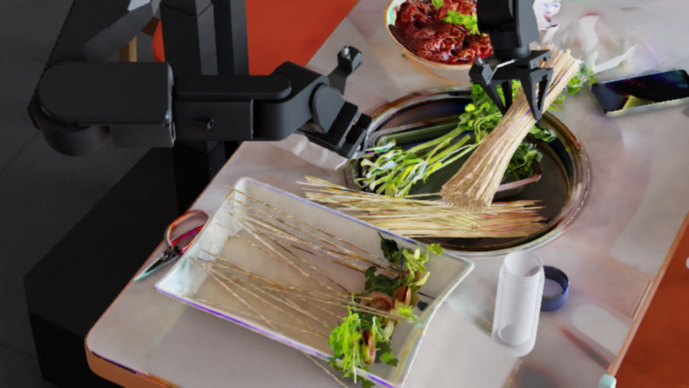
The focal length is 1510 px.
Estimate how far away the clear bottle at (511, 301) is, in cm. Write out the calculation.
True size ≈ 6.1 cm
Edges: (496, 300), (540, 305)
Size in pixels = sqrt((540 - 496)^2 + (305 - 300)^2) = 44 px
Depth = focal length * true size / size in pixels = 1510 * 6.1 / 44 = 209.3 cm
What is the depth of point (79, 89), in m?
1.90
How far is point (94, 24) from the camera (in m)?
1.96
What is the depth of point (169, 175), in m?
3.12
